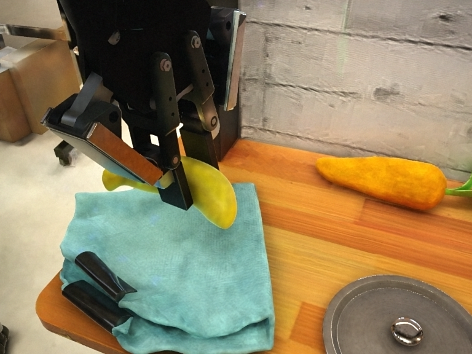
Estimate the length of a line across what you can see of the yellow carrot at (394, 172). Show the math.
Physical size ≈ 3.6 cm
Edge pixels: (390, 201), (397, 157)
Size in pixels = √((397 − 390)² + (201 − 157)²) = 45 px
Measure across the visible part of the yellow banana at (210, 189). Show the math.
Physical size ≈ 2.6 cm
Edge pixels: (191, 195), (231, 184)
Size in pixels = √((231 − 191)² + (195 − 184)²) = 41 px
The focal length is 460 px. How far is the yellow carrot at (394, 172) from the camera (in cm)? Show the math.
Distance = focal length × physical size / size in pixels = 460 × 3.6 / 45 = 36.8 cm
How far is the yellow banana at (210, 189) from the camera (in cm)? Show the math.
Distance = focal length × physical size / size in pixels = 460 × 2.6 / 41 = 29.2 cm
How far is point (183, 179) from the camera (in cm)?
27.5
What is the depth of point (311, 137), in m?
0.432
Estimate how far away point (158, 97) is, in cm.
22.9
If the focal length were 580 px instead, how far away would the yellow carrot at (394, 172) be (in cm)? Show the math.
Distance = focal length × physical size / size in pixels = 580 × 3.6 / 45 = 46.4 cm
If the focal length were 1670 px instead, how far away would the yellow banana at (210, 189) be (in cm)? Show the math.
Distance = focal length × physical size / size in pixels = 1670 × 2.6 / 41 = 105.9 cm
